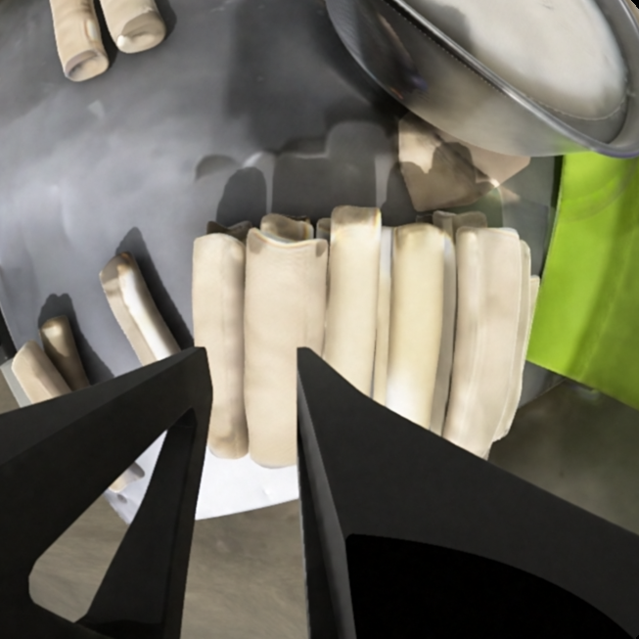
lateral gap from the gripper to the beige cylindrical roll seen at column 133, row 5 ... Left by 3.0in
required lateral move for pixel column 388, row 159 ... Right
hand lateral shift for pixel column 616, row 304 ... Right by 8.2in
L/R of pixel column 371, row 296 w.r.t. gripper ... Right
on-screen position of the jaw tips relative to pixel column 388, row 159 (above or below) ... Below
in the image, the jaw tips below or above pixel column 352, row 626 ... Above
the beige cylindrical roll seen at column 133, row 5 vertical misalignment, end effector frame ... Up by 5.9in
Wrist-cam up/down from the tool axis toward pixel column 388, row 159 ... Up
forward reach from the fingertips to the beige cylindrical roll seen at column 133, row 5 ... 4.0in
